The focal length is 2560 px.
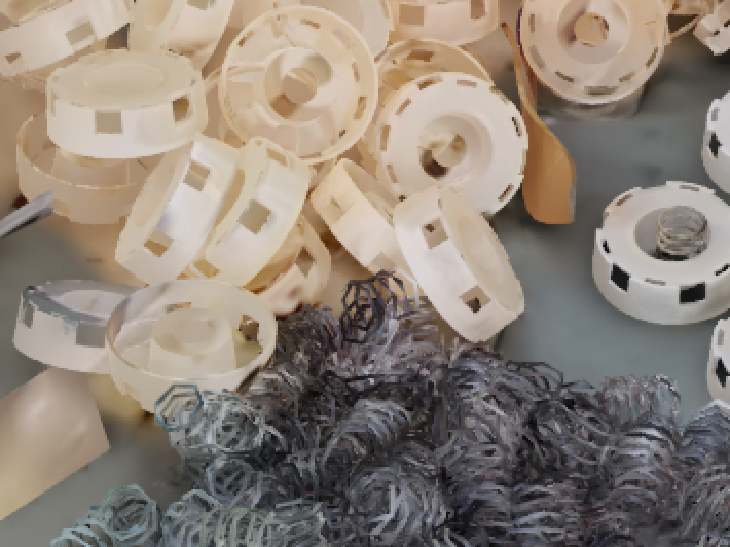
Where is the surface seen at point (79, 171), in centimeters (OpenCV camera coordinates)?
(-12.3, -4.4, 110.1)

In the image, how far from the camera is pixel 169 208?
1.017 meters

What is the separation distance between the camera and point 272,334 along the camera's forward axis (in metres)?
0.997

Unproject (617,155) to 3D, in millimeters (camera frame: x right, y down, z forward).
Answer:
(112, -52, 1131)

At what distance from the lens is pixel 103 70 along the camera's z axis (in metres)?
1.056

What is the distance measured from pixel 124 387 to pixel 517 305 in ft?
0.543

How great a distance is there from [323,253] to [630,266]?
12.6cm

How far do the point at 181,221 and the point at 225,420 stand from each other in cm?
9.8

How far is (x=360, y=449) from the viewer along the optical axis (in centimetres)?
98.5

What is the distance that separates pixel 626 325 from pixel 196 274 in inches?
7.09

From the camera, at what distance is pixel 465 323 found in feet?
3.347

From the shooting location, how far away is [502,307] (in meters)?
1.022

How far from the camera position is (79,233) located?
1.118 meters

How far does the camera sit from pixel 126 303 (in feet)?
3.314
